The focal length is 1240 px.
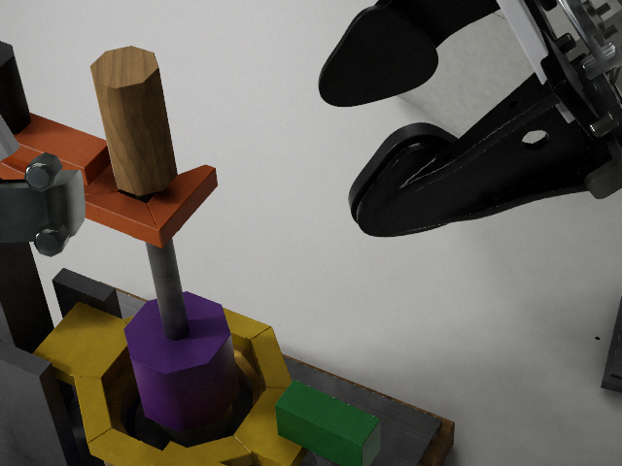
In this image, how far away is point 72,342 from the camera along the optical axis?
0.478 m

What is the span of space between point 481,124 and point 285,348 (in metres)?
0.210

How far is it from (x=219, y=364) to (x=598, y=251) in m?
0.253

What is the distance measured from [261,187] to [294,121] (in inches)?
2.21

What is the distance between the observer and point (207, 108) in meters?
0.707

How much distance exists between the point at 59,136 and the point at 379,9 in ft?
0.475

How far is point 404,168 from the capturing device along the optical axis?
1.367ft

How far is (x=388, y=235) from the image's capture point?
1.435 ft

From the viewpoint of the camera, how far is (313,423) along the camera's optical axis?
42.3cm

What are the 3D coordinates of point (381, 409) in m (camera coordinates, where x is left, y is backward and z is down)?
(-0.030, -0.527, 0.075)

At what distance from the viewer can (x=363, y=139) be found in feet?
2.238

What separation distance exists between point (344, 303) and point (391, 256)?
1.52 inches

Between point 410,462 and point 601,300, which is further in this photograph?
point 601,300

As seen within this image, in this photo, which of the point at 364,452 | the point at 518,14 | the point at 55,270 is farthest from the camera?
the point at 55,270

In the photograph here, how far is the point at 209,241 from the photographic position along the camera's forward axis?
63.1 centimetres

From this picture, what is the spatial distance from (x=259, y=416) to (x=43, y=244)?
0.242 metres

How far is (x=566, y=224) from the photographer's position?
628 millimetres

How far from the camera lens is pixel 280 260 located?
0.620 m

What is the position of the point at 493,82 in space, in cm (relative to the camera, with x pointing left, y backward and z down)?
(-9.4, -63.7, -7.8)

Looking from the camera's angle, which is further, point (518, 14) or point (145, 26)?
point (145, 26)

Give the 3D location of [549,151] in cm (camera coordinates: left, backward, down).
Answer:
(-7.9, -41.2, -2.7)

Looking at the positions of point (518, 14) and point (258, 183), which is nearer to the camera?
point (518, 14)

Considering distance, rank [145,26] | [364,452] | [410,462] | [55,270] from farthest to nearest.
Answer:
[145,26]
[55,270]
[410,462]
[364,452]
